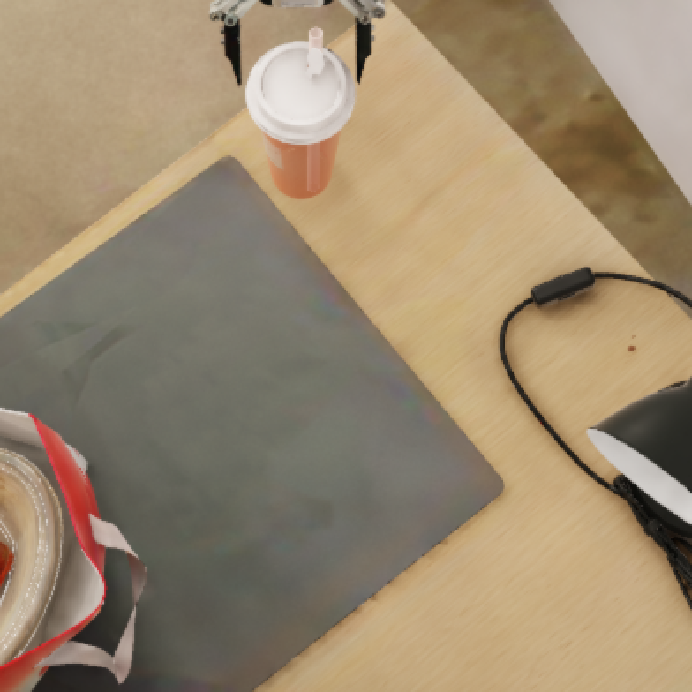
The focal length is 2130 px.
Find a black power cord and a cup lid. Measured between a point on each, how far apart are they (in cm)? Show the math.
Black power cord: at (556, 288), depth ≈ 189.3 cm
Cup lid: at (290, 90), depth ≈ 178.3 cm
Gap across the image ≈ 29.3 cm
Depth gap = 189.3 - 178.3 = 11.0 cm
Straight-line distance = √(gap across the image² + depth gap²) = √(29.3² + 11.0²) = 31.3 cm
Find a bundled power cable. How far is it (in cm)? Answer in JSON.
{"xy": [673, 553], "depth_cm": 181.5}
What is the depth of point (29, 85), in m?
2.793
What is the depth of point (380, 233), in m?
1.936
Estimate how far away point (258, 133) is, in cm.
197.2
